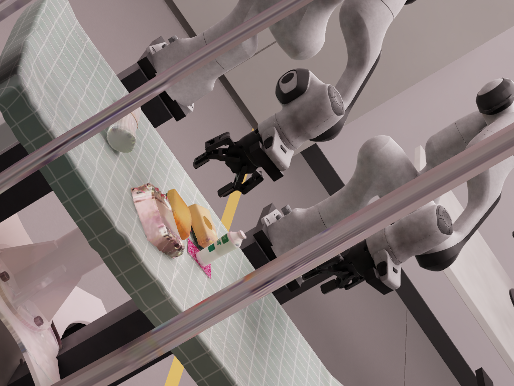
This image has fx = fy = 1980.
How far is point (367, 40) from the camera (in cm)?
427.5
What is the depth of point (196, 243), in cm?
435.1
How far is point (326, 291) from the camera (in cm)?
439.8
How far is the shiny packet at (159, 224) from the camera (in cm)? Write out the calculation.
Actual span ≈ 16.4 cm
Edge pixels: (145, 184), (171, 257)
Span in pixels = √((171 - 145)² + (257 - 184)²) = 77 px
Distance = focal length · actual span / span in pixels = 1980 · 16.4 / 77 = 421.7 cm
